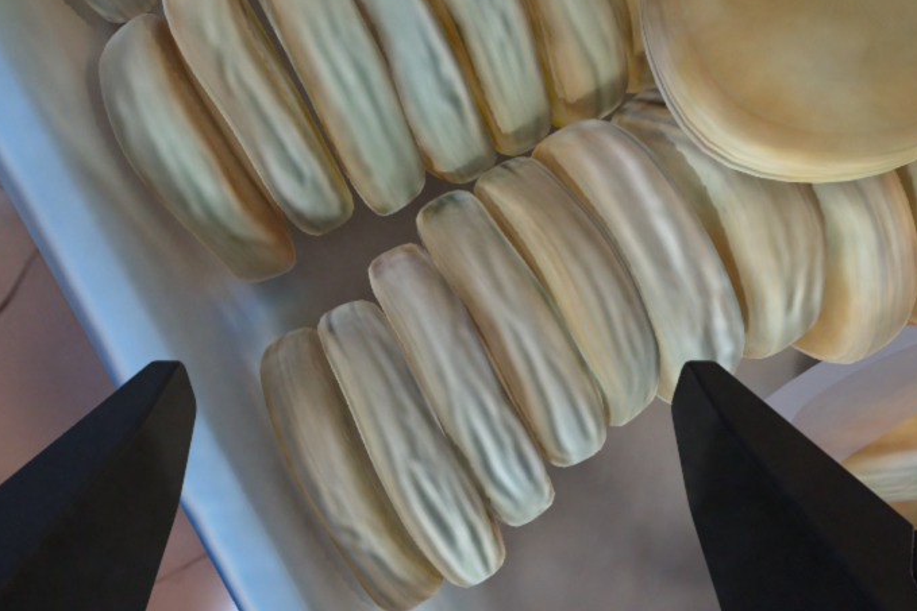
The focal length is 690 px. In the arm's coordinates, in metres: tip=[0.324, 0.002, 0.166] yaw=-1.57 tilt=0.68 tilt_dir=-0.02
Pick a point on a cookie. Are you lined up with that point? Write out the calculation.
Cookie: pixel (489, 412)
Going straight down, the gripper lands at: (430, 352)
Offset right in the image: about 0.017 m
Offset up in the image: about -0.017 m
Image right, in the arm's axes = (cos(yaw), sin(yaw)) = (cos(-1.57), sin(-1.57)) = (0.001, -1.000)
Image up, in the arm's axes = (-sin(yaw), cos(yaw)) = (1.000, 0.001)
Move = offset right * image right + offset up * image up = 0.017 * (0.001, -1.000) + (-0.017) * (1.000, 0.001) = (-0.017, -0.017) m
New position = tip + move = (0.324, 0.002) + (-0.017, -0.017) = (0.307, -0.015) m
Distance to move = sqrt((-0.017)^2 + (-0.017)^2) = 0.024 m
Lined up (within 0.02 m)? 0.024 >= 0.02, so no
